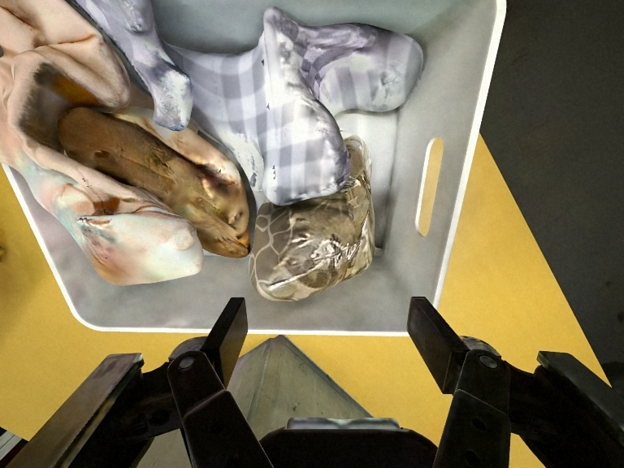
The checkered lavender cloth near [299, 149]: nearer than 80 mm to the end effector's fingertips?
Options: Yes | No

No

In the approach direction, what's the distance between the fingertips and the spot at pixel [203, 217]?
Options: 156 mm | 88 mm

156 mm

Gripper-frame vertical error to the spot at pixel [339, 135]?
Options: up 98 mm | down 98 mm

up 98 mm

